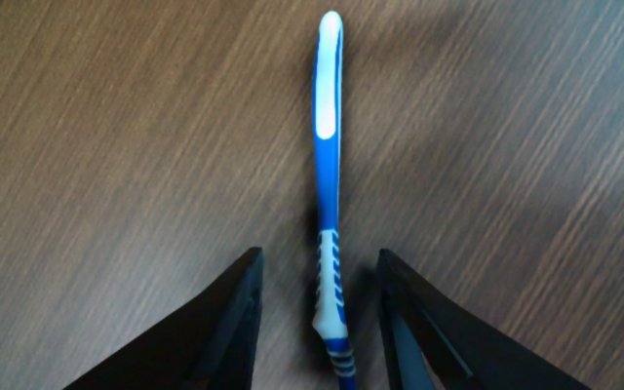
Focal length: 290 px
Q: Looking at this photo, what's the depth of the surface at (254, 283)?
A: 8.8 cm
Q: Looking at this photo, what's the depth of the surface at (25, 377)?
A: 12.7 cm
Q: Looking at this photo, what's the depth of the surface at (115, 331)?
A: 12.2 cm
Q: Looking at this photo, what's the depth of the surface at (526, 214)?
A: 10.3 cm
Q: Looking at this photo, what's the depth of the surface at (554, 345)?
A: 10.2 cm
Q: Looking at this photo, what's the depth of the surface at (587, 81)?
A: 10.1 cm
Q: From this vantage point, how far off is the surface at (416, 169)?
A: 10.8 cm
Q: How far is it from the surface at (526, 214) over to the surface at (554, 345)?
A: 4.7 cm
